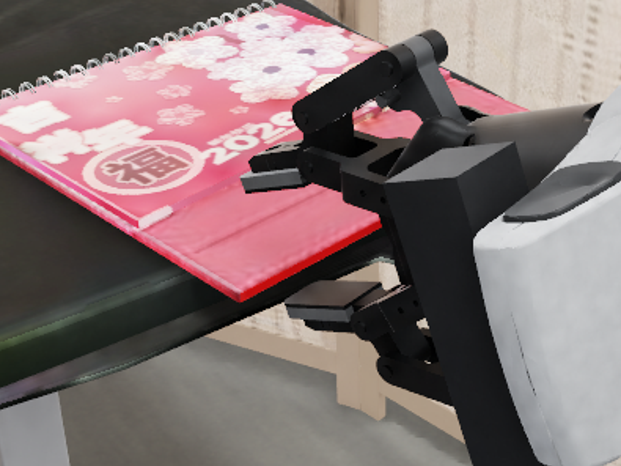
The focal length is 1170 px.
Please report the distance between the lens and the point at (220, 55). (Unit: centimetres) 64 centimeters.
I'm trying to tell which is farther from the camera, the point at (417, 304) or the point at (269, 225). The point at (269, 225).
Do you think the point at (365, 88) or the point at (169, 323) is closer to the camera? The point at (365, 88).
Checking: how far is the point at (209, 54) from my camera right now, in centimetres? 64 centimeters.
Does the point at (244, 307) lie beyond 64 centimeters of the camera? No.
Please give distance of the point at (244, 307) from the point at (220, 55). (Unit: centimetres) 19 centimeters.
distance from the point at (169, 323) to the point at (365, 88), in centimetres? 16 centimeters.
